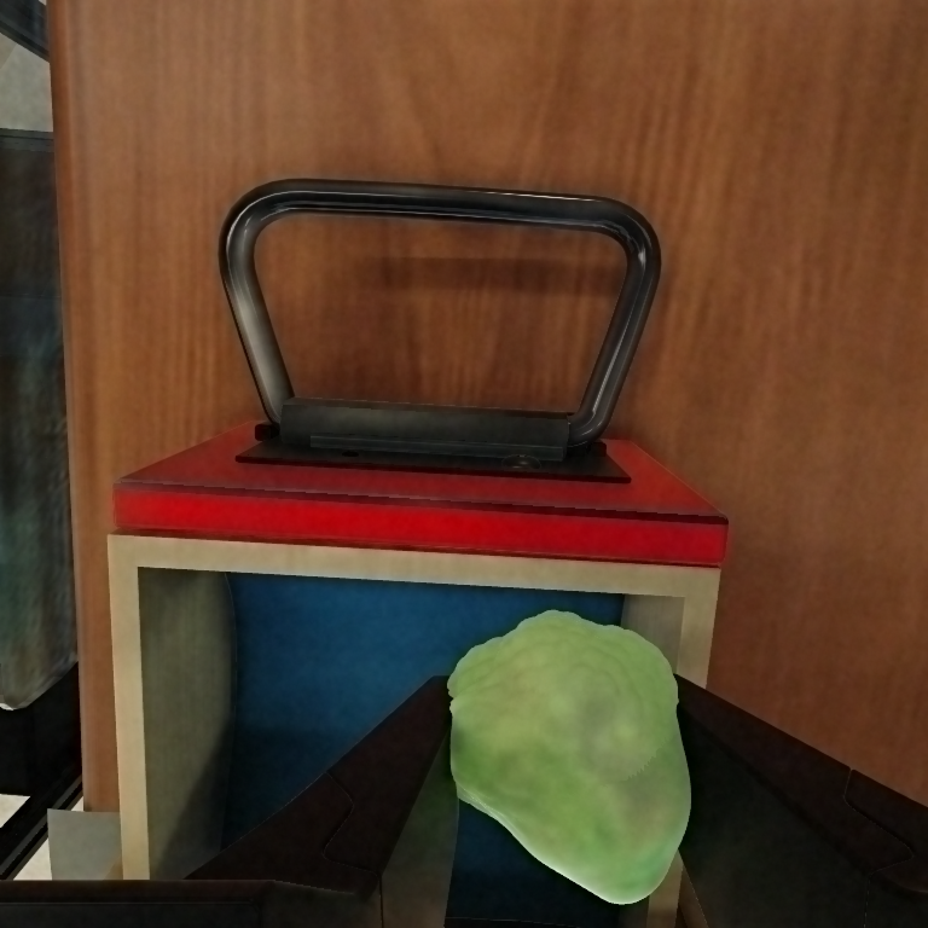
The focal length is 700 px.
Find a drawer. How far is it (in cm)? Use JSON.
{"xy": [295, 508], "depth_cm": 12.7}
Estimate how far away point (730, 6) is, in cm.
18.7
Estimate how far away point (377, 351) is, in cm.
20.6
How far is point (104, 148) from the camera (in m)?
0.196
